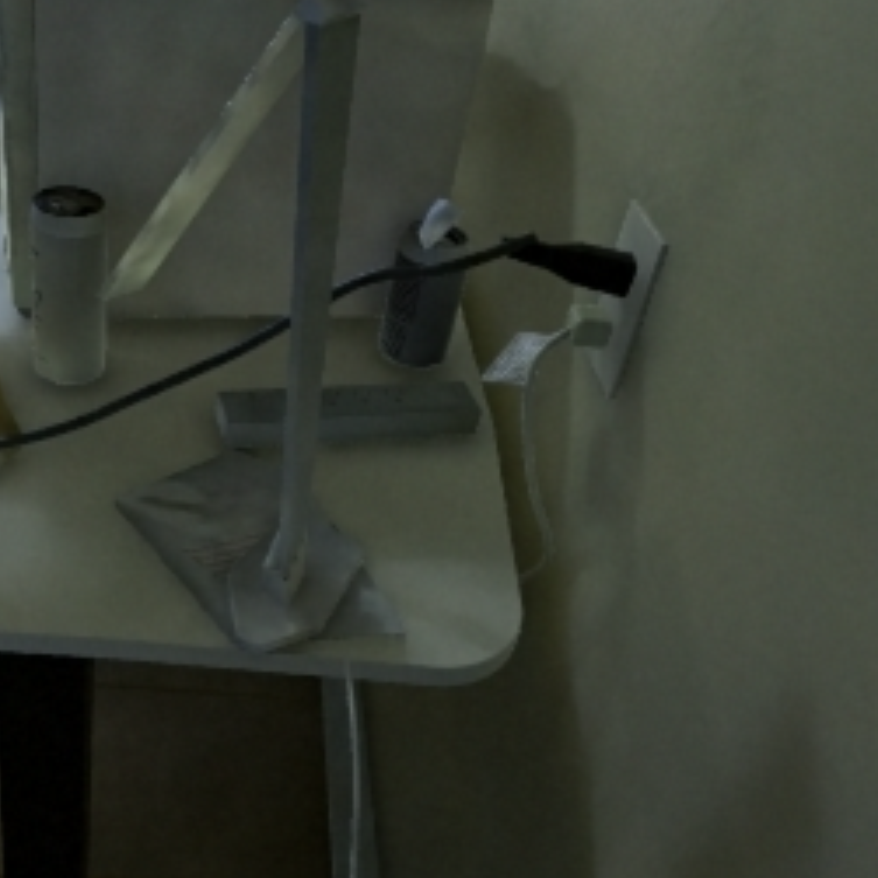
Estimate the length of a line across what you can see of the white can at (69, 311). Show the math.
Physical size ~ 15.7 cm
Edge pixels: (69, 185), (69, 384)
Size in the image = 384 - 185 = 199 px
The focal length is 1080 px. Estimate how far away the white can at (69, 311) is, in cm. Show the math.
Depth = focal length * physical size / size in the image = 1080 * 15.7 / 199 = 85.2 cm
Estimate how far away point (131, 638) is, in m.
0.696
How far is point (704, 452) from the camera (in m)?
0.606
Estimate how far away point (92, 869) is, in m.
1.380
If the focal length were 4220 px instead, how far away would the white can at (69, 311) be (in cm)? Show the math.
Depth = focal length * physical size / size in the image = 4220 * 15.7 / 199 = 332.9 cm
